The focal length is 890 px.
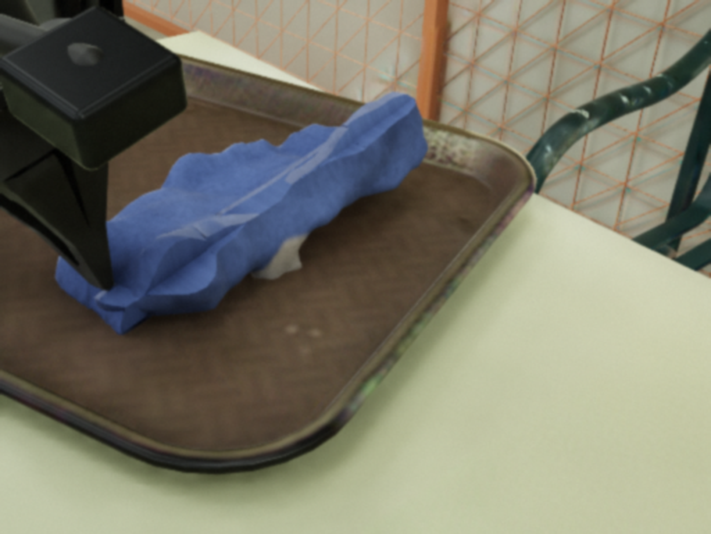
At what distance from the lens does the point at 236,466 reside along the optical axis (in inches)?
12.13

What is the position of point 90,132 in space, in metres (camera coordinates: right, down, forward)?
(-0.077, -0.039, 0.259)

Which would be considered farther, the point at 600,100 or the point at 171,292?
the point at 600,100

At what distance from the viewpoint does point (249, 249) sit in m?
0.410

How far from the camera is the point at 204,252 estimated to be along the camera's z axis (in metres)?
0.401

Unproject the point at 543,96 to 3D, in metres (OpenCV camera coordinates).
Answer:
(0.398, -0.360, 1.886)

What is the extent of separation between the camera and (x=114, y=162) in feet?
1.746

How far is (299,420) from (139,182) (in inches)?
8.51

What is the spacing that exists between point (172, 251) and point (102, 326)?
0.051m

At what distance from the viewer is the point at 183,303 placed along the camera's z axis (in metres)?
0.388

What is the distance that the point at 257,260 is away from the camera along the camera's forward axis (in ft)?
1.381

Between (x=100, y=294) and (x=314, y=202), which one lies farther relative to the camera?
(x=314, y=202)

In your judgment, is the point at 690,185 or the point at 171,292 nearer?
the point at 171,292

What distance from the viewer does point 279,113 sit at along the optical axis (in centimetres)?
59.3

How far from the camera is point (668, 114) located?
1.674 meters

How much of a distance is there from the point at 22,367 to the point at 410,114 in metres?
0.231

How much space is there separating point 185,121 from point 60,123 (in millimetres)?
330
